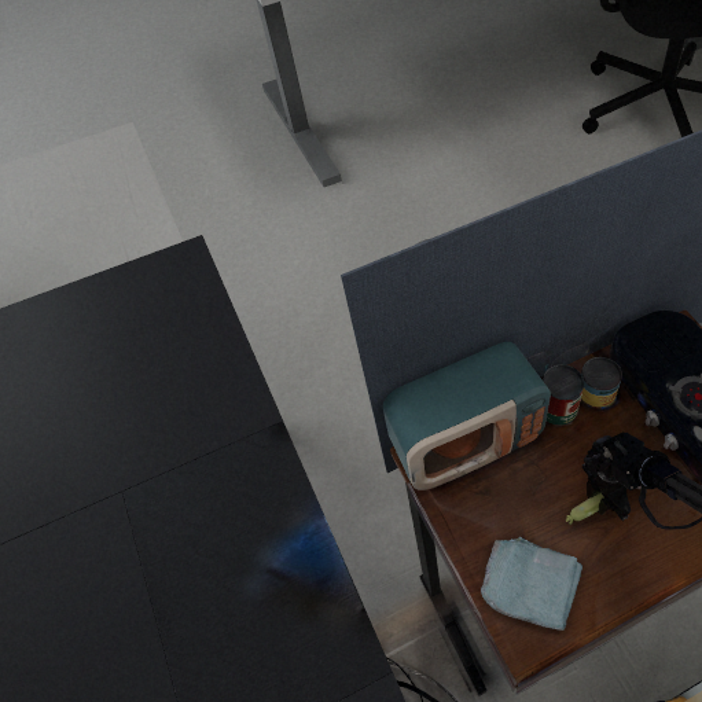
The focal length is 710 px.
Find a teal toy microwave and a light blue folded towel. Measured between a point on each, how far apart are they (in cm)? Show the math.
Teal toy microwave: at (456, 415), depth ~ 101.0 cm
Light blue folded towel: at (547, 581), depth ~ 100.7 cm
Offset across the image ~ 26.8 cm
Depth offset = 101.0 - 100.7 = 0.3 cm
Distance = sqrt(offset across the image**2 + depth offset**2) = sqrt(26.8**2 + 0.3**2) = 26.8 cm
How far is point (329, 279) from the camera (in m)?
2.269
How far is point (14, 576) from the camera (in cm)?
100.9
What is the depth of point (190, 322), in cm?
125.8
